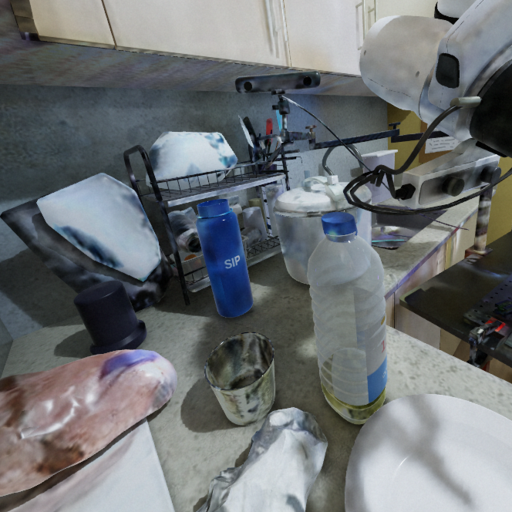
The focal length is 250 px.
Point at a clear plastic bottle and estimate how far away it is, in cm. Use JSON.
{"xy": [335, 295], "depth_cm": 27.1}
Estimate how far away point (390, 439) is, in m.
0.294
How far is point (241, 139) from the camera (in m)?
0.959
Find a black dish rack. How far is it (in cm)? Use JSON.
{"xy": [157, 194], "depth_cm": 58.5}
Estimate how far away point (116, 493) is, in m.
0.286
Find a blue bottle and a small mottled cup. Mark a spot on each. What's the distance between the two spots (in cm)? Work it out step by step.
Blue bottle: pixel (218, 250), depth ≈ 52.6 cm
Small mottled cup: pixel (232, 375), depth ≈ 40.9 cm
Gap in the image plane ≈ 20.6 cm
Depth gap = 52.6 - 40.9 = 11.7 cm
Straight-line distance = sqrt(gap in the image plane^2 + depth gap^2) = sqrt(20.6^2 + 11.7^2) = 23.7 cm
